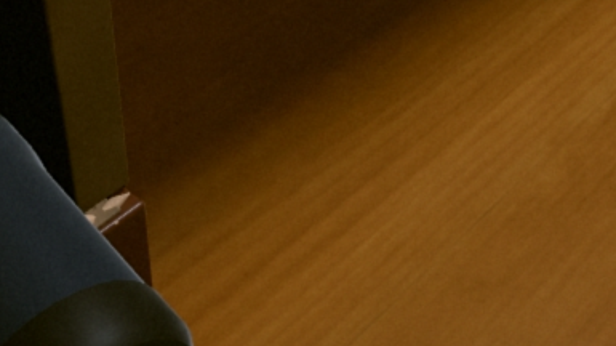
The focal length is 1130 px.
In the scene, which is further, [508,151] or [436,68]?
[436,68]

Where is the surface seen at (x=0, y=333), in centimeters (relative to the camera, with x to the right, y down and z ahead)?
(-5.0, 2.6, 18.5)

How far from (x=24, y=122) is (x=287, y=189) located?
0.141m

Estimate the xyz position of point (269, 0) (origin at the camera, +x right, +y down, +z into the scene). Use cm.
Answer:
(-1.5, -6.9, 45.1)

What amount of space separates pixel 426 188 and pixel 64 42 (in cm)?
18.3

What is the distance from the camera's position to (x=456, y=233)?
368mm

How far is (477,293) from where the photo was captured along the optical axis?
1.151 ft

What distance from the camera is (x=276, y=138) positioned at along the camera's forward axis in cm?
39.6

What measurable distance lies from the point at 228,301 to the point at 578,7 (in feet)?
0.670

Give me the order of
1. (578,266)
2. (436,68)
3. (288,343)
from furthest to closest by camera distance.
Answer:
(436,68)
(578,266)
(288,343)

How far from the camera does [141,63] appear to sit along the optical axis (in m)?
0.422

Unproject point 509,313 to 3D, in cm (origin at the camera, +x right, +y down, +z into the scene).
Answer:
(6.2, 4.3, 34.6)

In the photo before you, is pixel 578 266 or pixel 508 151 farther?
pixel 508 151

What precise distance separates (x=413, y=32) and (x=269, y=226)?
11.6cm

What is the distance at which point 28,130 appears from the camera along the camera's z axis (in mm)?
251

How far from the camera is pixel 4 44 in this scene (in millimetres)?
236

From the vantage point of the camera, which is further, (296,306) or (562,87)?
(562,87)

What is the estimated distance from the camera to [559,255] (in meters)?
0.363

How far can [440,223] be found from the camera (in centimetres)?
37.1

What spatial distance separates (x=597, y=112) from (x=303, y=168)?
11.3 centimetres

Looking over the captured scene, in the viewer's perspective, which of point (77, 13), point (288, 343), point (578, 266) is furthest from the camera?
point (578, 266)

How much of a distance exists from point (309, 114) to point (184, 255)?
7.8cm

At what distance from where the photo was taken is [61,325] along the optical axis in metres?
0.184
